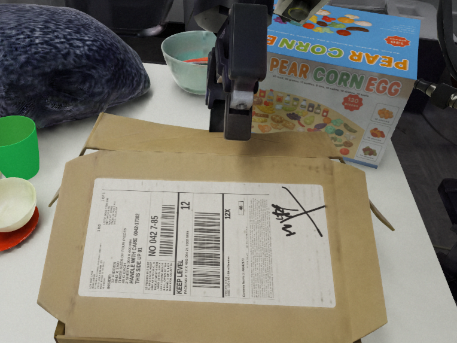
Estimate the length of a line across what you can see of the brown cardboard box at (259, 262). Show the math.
True size: about 27.2 cm
Edges: (48, 244), (380, 273)
Size in pixels = sqrt((380 - 48)^2 + (273 - 244)^2) = 333 px
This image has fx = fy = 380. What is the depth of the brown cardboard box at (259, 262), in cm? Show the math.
Depth = focal length * true size / size in pixels = 380 * 27.2 / 333 = 31.0 cm
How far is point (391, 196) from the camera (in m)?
0.566
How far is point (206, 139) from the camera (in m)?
0.381
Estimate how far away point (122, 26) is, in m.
1.537
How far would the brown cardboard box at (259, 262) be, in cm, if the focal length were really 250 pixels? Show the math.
Depth = focal length * true size / size in pixels = 250 * 27.2 / 333 = 20.4 cm
